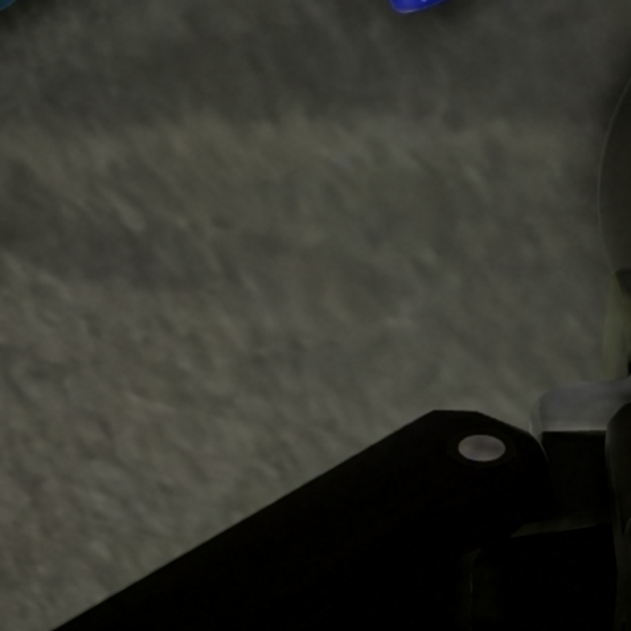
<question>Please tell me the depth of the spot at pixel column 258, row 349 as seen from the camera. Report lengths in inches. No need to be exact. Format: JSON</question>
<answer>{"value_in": 10}</answer>
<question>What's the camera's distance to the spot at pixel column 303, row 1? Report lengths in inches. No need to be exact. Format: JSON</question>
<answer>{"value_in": 9}</answer>
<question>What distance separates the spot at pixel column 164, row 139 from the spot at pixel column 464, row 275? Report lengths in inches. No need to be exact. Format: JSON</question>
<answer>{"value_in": 2}</answer>
